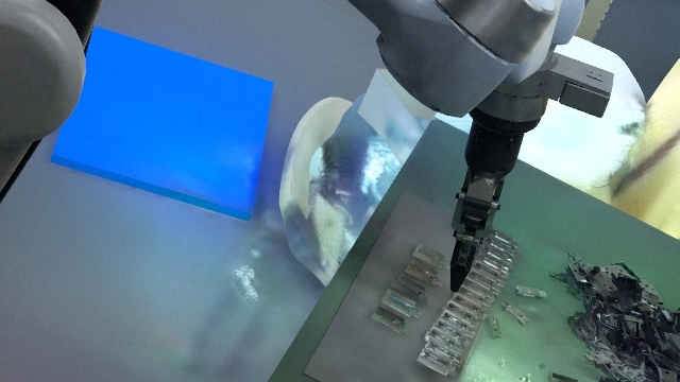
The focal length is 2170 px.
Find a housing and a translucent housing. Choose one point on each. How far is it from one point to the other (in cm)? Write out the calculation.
Housing: at (442, 336), depth: about 205.0 cm
Translucent housing: at (405, 304), depth: about 208.3 cm
Offset across the image: about 4.5 cm
Depth offset = 208.3 - 205.0 = 3.3 cm
Distance = sqrt(offset across the image^2 + depth offset^2) = sqrt(4.5^2 + 3.3^2) = 5.6 cm
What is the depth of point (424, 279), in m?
2.130
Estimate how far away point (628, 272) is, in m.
2.297
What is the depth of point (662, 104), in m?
3.573
